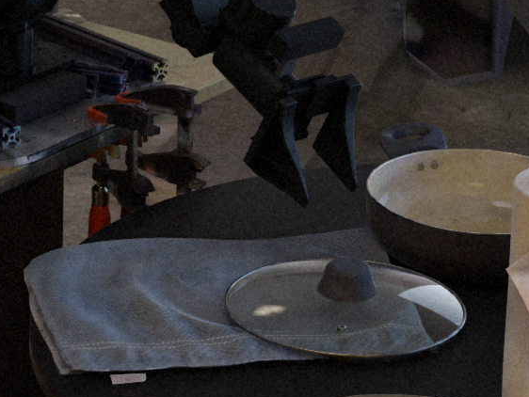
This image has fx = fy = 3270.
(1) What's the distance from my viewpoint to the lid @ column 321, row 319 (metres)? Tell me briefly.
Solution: Maybe 3.55 m.
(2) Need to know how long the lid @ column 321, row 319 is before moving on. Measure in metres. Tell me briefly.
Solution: Estimated 0.27 m.
